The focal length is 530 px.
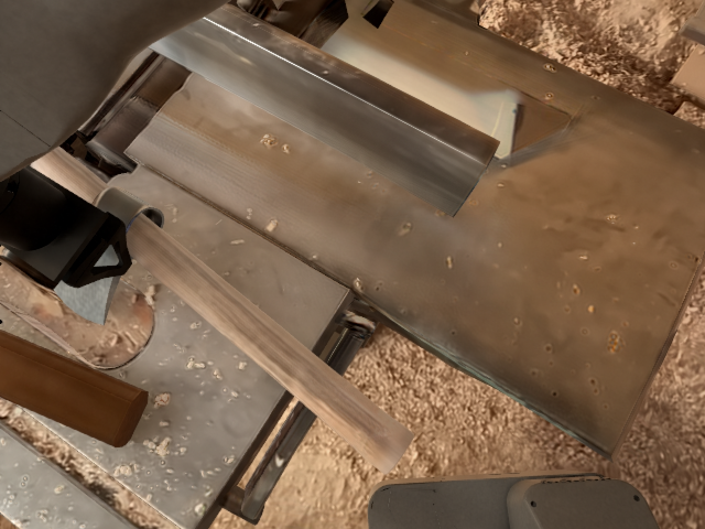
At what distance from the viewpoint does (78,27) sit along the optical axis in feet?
0.790

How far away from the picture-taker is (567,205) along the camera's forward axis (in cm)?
55.5

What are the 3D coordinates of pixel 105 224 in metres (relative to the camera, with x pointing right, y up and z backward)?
(-0.210, 0.034, -0.451)

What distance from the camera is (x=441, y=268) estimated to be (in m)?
0.537

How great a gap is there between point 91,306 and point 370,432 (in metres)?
0.292

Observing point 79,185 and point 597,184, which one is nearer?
point 79,185

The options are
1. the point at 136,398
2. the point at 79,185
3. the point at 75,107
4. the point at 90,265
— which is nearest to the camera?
the point at 75,107

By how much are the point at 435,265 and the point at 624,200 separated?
8.31 inches

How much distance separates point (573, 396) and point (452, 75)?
1.221 ft

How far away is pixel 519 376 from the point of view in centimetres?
49.9

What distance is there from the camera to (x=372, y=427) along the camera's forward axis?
0.447 meters

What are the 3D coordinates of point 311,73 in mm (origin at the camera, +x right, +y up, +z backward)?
(-36, 168, -466)

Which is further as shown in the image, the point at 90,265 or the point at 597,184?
the point at 597,184

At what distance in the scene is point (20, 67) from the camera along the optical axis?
9.78 inches

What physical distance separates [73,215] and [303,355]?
0.220 metres

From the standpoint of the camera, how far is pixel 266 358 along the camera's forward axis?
0.468m

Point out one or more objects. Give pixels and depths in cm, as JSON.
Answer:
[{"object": "light wooden rod", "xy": [358, 429], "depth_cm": 44.6}, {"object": "wooden handle blank", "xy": [72, 407], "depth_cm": 46.7}, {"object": "planer fence", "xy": [277, 51], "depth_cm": 47.3}]

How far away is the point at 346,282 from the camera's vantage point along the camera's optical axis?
0.536 m
